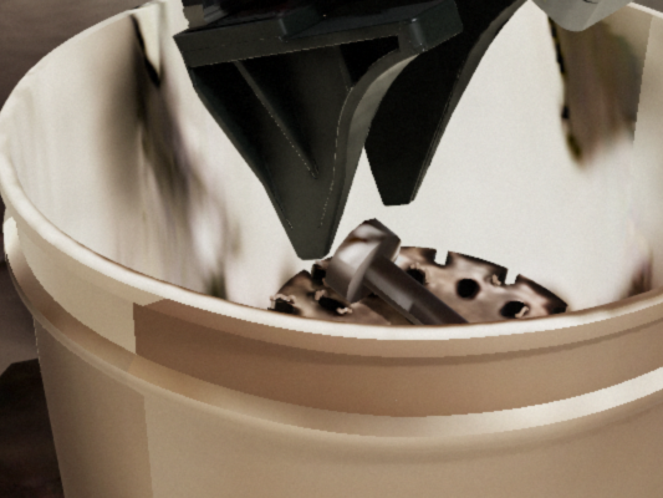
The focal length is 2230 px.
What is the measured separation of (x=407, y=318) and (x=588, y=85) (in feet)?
0.404

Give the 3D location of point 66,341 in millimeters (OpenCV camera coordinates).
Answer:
(-77, 27, 650)

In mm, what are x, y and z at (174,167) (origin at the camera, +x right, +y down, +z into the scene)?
(-56, -29, 804)

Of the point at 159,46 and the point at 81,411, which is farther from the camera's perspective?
the point at 159,46

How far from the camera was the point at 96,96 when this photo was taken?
76.3cm

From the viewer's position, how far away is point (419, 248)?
0.779 m

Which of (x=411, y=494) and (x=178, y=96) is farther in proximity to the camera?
(x=178, y=96)

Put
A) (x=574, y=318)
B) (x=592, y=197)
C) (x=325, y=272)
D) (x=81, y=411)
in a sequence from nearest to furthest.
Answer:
(x=574, y=318)
(x=81, y=411)
(x=325, y=272)
(x=592, y=197)

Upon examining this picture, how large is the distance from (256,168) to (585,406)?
0.154 metres

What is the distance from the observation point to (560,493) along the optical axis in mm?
635

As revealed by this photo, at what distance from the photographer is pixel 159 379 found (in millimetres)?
626

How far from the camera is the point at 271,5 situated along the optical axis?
705 mm

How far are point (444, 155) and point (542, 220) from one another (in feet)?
0.145

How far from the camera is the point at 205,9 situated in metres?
0.688

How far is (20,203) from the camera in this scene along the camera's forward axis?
65.3 centimetres

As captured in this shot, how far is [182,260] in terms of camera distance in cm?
82.0

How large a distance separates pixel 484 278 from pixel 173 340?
18.0 centimetres
